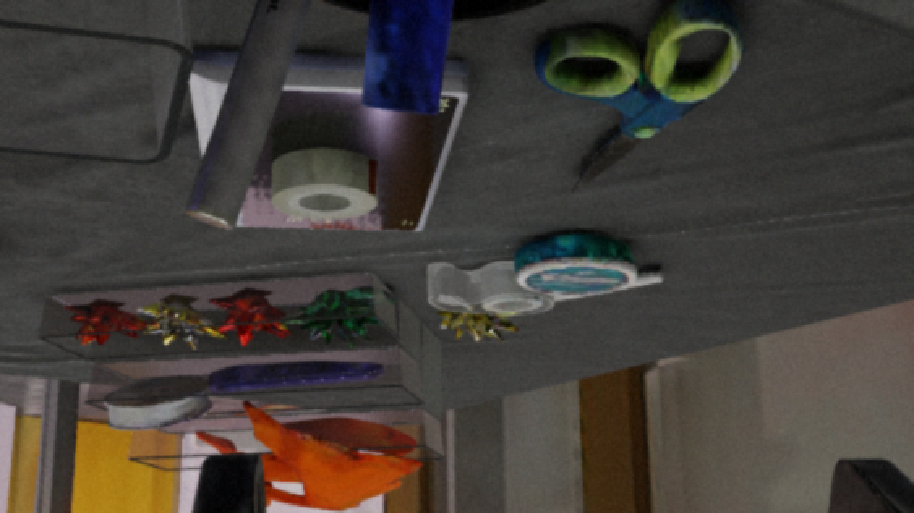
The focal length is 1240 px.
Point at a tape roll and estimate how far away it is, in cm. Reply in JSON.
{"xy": [303, 183], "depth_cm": 59.5}
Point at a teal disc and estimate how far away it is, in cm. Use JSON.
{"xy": [610, 269], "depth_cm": 78.3}
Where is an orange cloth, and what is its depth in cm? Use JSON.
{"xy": [344, 489], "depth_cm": 100.2}
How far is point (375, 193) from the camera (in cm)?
60.7
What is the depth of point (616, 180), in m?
0.687
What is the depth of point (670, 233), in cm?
77.1
